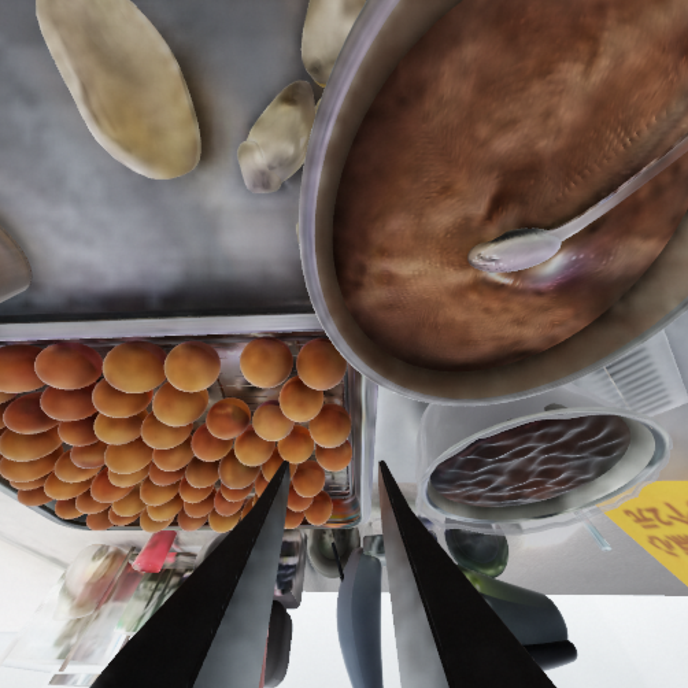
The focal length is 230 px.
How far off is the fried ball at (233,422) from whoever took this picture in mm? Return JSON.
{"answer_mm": 191}

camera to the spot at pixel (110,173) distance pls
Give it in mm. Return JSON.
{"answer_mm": 138}

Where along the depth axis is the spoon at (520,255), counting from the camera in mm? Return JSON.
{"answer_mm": 105}

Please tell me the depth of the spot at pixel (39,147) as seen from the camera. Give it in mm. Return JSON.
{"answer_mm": 131}

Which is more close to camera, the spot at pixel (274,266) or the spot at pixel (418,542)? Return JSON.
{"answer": "spot at pixel (418,542)"}

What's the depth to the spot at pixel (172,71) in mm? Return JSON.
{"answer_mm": 100}

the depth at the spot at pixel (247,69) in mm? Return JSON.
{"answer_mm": 116}

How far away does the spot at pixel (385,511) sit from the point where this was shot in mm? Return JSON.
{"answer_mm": 93}

